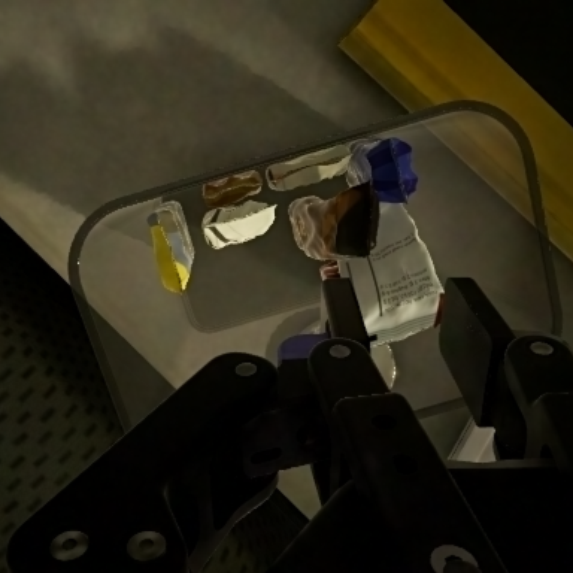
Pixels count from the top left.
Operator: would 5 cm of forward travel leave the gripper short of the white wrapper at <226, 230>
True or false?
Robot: True
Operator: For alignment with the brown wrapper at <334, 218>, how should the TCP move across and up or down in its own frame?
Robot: Left by 0.4 cm and down by 1.1 cm
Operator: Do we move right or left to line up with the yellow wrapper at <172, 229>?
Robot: Left
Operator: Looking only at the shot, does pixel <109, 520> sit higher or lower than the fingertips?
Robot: Lower
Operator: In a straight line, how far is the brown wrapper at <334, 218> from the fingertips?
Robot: 10.7 cm
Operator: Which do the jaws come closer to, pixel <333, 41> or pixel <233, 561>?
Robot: Pixel <333, 41>
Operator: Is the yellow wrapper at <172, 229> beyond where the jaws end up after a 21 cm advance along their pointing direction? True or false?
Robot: False
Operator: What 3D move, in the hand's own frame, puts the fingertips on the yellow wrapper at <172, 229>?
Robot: Left by 7.4 cm, down by 1.9 cm and forward by 11.9 cm
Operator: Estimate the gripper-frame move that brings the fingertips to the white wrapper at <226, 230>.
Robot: Left by 5.0 cm, down by 1.8 cm and forward by 11.1 cm
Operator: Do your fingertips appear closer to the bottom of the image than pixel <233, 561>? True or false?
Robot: False
